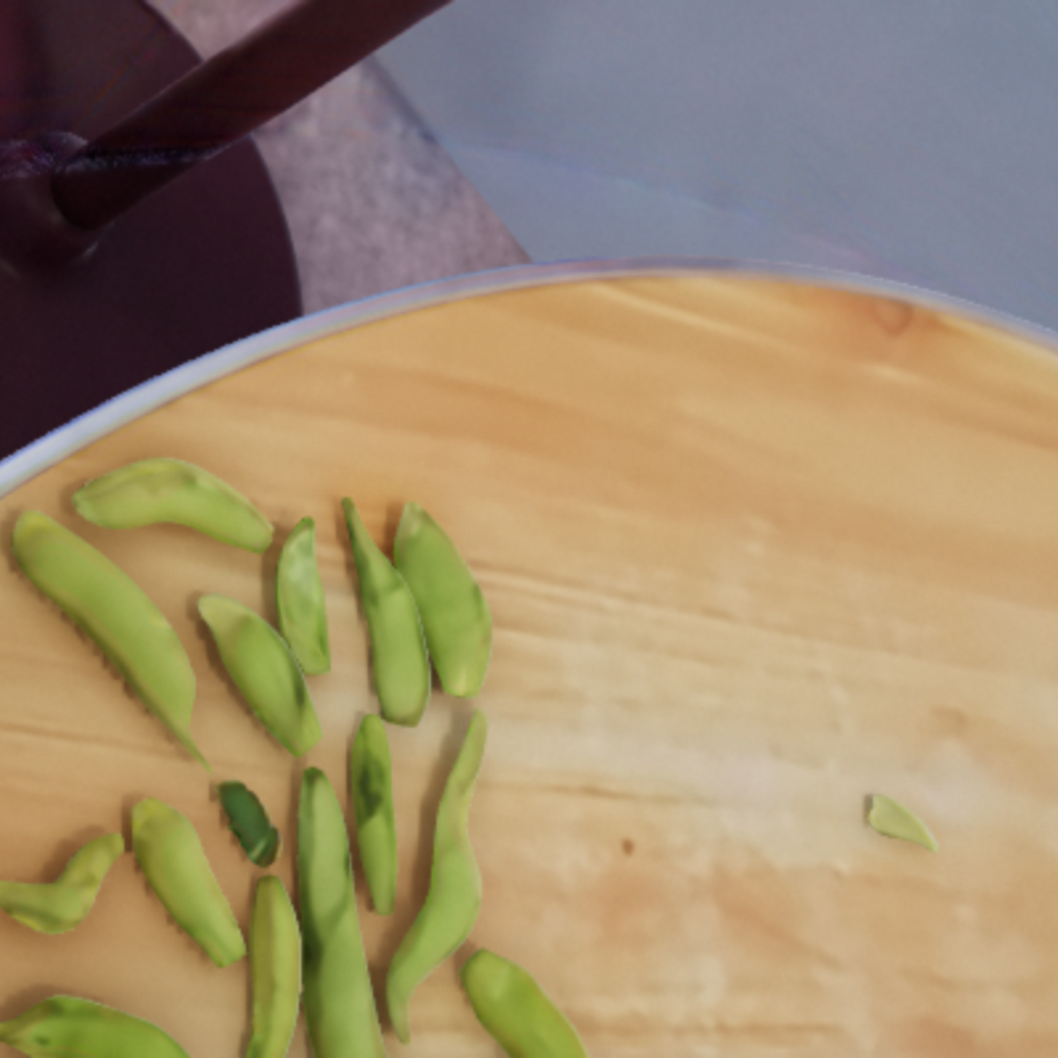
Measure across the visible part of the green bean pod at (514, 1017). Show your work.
Actual span ≈ 1.5 cm
Edges: (492, 1036), (544, 994)
Apparent span = √((544 − 492)² + (1036 − 994)²) = 67 px
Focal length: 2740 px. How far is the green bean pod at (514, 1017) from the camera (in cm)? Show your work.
Depth = focal length × actual span / apparent span = 2740 × 1.5 / 67 = 61.3 cm
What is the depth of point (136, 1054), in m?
0.554
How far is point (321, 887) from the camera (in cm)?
60.1
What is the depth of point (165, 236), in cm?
160.8
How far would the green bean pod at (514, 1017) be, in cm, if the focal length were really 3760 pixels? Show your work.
Depth = focal length × actual span / apparent span = 3760 × 1.5 / 67 = 84.2 cm
